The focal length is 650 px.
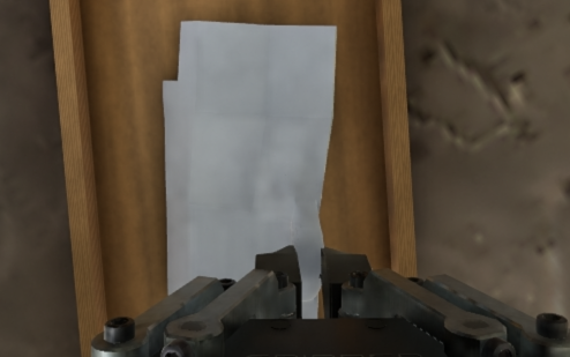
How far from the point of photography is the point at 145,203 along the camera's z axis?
0.303 meters

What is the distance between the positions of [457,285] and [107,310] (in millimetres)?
207

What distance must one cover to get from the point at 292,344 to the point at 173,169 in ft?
0.554

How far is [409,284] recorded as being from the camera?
146 mm

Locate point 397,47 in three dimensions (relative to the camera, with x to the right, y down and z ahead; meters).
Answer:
(0.049, -0.056, 0.278)

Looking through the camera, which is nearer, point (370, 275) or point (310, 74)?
point (370, 275)

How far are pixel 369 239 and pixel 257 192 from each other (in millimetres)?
77

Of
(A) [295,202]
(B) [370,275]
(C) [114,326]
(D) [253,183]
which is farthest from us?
(D) [253,183]

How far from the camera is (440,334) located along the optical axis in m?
0.131

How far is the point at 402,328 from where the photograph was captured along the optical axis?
139mm

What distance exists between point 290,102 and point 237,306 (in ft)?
0.438

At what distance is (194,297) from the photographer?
0.460 feet

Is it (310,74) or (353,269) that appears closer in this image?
(353,269)

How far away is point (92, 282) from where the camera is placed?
29.1 centimetres

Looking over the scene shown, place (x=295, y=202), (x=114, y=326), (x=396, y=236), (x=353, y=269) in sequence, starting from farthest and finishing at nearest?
(x=396, y=236) → (x=295, y=202) → (x=353, y=269) → (x=114, y=326)

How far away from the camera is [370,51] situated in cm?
29.5

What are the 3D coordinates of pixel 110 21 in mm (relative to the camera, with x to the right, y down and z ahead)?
(-79, -71, 289)

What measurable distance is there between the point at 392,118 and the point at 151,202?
0.382ft

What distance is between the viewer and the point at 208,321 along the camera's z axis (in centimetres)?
12.6

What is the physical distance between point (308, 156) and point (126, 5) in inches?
4.52

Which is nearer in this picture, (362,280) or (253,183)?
(362,280)

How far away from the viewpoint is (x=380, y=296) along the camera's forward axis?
0.500ft

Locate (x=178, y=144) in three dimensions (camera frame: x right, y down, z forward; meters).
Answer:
(-0.046, -0.015, 0.283)
